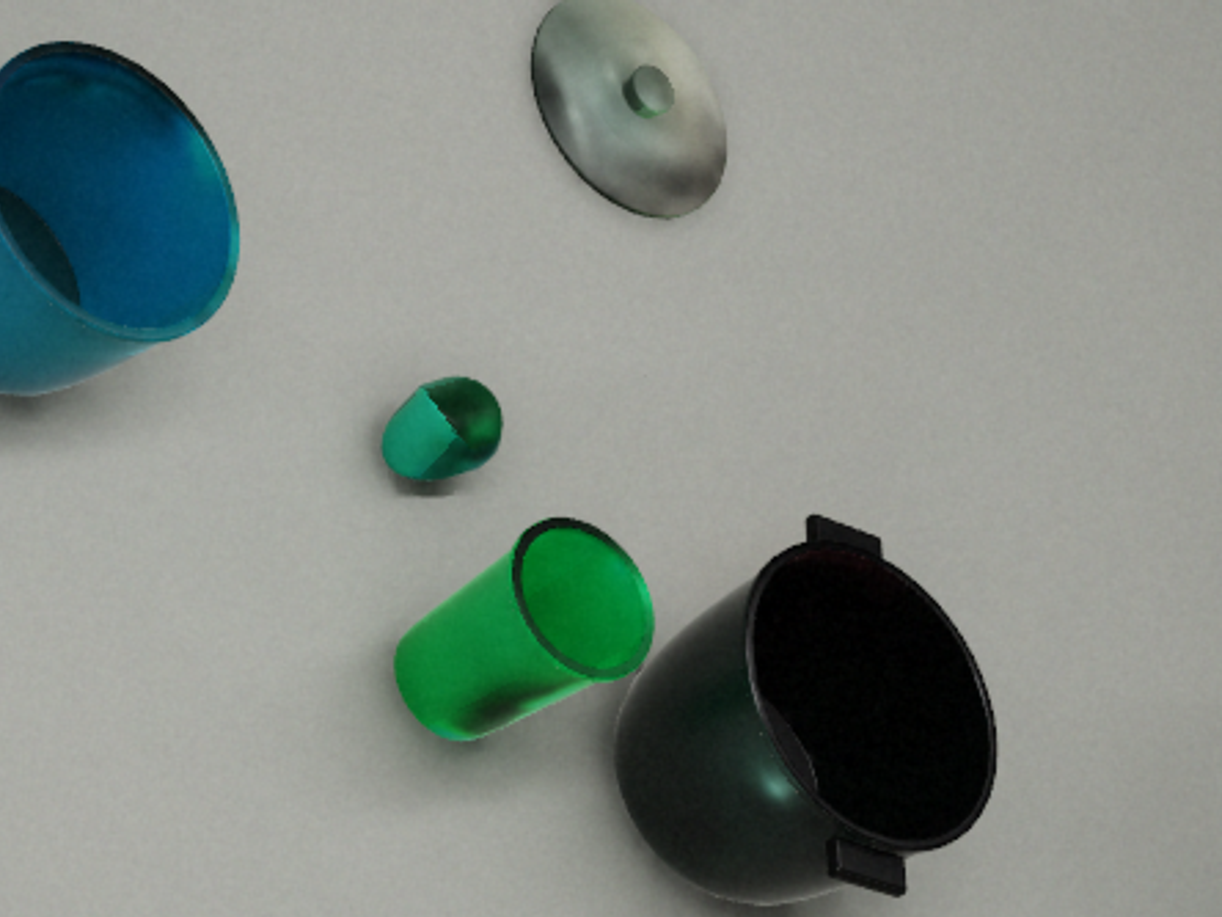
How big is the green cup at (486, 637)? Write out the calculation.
Real size ≈ 9.2 cm
Edge pixels: (396, 676), (640, 573)
Size in the image = √((640 - 396)² + (676 - 573)²) = 265 px
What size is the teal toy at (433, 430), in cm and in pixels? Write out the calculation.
Real size ≈ 4.3 cm
Edge pixels: (380, 444), (500, 414)
Size in the image = √((500 - 380)² + (444 - 414)²) = 124 px
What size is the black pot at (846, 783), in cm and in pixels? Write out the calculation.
Real size ≈ 13.6 cm
Edge pixels: (671, 868), (951, 619)
Size in the image = √((951 - 671)² + (868 - 619)²) = 375 px
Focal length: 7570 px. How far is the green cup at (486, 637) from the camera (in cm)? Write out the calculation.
Depth = focal length × real size / size in the image = 7570 × 9.2 / 265 = 262.8 cm
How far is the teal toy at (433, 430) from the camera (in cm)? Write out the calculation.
Depth = focal length × real size / size in the image = 7570 × 4.3 / 124 = 262.5 cm
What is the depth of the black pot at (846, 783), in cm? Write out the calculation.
Depth = focal length × real size / size in the image = 7570 × 13.6 / 375 = 274.5 cm
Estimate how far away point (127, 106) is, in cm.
255.3
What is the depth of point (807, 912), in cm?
268.9
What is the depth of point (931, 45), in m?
2.913
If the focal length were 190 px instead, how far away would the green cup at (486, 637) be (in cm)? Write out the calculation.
Depth = focal length × real size / size in the image = 190 × 9.2 / 265 = 6.6 cm
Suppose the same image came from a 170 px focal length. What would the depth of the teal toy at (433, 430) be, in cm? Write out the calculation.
Depth = focal length × real size / size in the image = 170 × 4.3 / 124 = 5.9 cm
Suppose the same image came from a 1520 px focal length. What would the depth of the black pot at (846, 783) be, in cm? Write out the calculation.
Depth = focal length × real size / size in the image = 1520 × 13.6 / 375 = 55.1 cm
